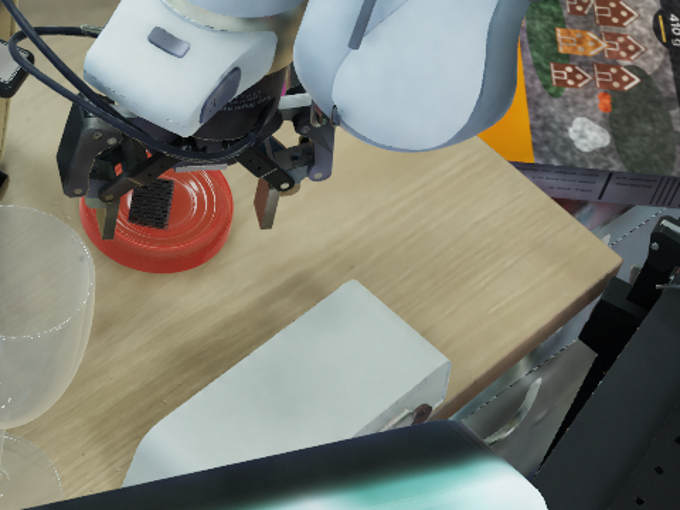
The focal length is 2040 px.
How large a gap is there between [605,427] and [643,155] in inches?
16.24

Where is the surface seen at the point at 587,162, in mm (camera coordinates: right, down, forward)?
(184, -69, 1525)

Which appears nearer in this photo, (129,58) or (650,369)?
(129,58)

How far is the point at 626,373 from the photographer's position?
1.200 meters

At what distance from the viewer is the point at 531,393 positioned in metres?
1.787

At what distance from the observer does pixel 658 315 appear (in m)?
1.232

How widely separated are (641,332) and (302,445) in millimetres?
246

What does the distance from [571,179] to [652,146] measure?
70 mm

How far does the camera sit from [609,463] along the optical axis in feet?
3.802

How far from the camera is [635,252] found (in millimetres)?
1732

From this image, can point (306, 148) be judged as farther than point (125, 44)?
Yes

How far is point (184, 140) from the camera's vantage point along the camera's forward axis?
1094 millimetres

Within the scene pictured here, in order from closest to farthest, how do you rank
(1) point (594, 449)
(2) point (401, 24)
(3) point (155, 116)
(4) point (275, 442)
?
(2) point (401, 24) < (3) point (155, 116) < (4) point (275, 442) < (1) point (594, 449)

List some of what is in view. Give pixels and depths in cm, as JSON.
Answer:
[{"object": "clear wine glass", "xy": [34, 340], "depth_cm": 92.3}]

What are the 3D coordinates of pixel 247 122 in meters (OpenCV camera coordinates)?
(-0.048, -0.069, 1.063)

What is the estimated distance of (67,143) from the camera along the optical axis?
110.2cm

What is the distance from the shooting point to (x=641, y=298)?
49.83 inches

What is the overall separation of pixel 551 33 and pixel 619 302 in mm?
388
